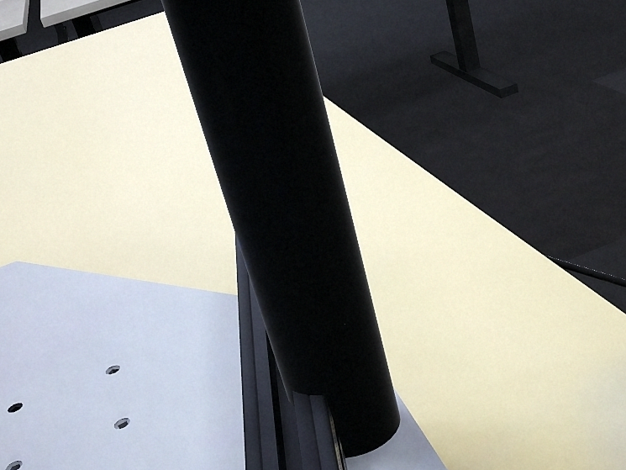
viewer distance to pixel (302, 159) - 23 centimeters
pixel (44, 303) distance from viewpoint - 44 centimeters
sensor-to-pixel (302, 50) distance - 22 centimeters
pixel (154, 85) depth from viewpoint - 81 centimeters
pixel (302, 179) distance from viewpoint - 23 centimeters
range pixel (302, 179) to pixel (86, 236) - 32 centimeters
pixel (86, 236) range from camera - 53 centimeters
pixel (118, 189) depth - 59 centimeters
